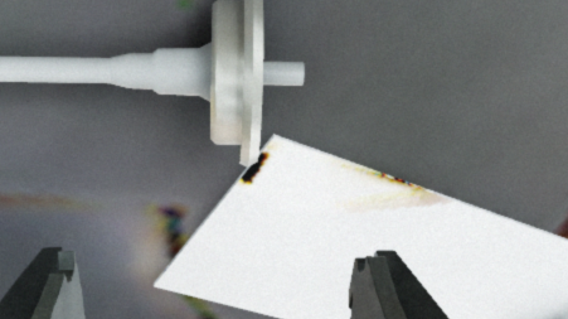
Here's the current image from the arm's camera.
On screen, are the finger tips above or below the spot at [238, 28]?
Below
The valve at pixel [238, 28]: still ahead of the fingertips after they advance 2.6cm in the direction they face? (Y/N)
Y
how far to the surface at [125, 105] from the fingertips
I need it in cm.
About 6cm
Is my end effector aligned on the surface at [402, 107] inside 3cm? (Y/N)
N
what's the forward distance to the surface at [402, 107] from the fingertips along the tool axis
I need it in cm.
About 6cm
